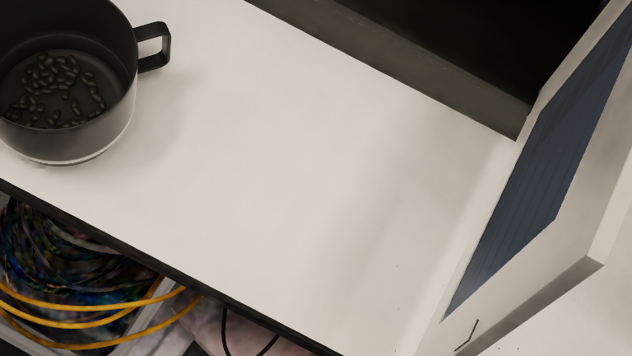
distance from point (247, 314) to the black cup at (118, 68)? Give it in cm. 22.9 centimetres
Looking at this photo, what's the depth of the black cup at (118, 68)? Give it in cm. 82.3 centimetres
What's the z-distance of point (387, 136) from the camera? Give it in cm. 85.4 centimetres
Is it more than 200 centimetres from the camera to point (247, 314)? No
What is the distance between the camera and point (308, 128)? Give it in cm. 84.5 centimetres
